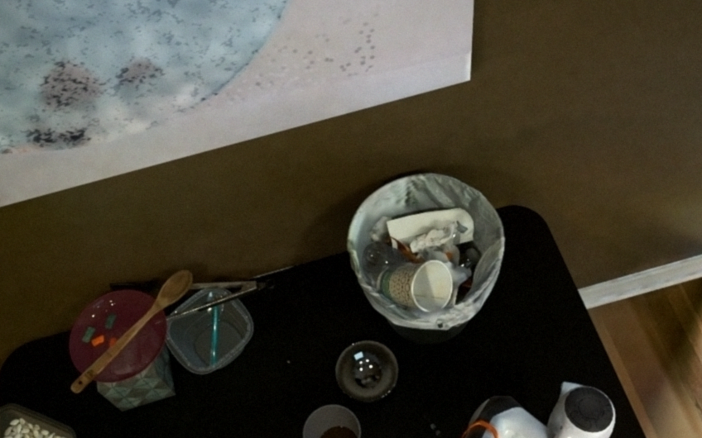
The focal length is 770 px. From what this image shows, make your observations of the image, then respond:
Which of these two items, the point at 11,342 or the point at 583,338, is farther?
the point at 11,342

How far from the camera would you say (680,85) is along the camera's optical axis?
1.451 metres

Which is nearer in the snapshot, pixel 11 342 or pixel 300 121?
pixel 300 121

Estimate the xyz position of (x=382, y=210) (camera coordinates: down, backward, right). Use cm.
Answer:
(-1.6, -144.1, 5.8)

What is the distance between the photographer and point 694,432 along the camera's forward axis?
2.073 metres

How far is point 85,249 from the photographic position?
141.8 cm

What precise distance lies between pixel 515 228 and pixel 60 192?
0.921 metres

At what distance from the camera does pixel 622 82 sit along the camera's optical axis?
1.397 metres

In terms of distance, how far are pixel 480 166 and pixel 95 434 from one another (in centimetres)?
93.0

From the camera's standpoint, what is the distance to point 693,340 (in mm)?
2202

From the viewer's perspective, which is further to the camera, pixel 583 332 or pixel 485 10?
pixel 583 332

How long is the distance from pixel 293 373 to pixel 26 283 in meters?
0.540

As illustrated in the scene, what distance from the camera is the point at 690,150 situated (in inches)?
65.98

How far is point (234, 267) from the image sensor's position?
1.614 m

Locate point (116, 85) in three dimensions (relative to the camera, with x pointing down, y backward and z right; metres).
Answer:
(-0.177, -1.029, -0.311)

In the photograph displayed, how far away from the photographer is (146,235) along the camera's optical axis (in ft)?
4.695

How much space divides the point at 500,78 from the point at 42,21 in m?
0.729

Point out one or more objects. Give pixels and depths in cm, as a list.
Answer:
- translucent plastic cup (343, 430): 139.7 cm
- trash bin (414, 188): 143.3 cm
- paper cup (395, 289): 128.3 cm
- small round bowl (365, 381): 151.5 cm
- wooden spoon (178, 278): 149.7 cm
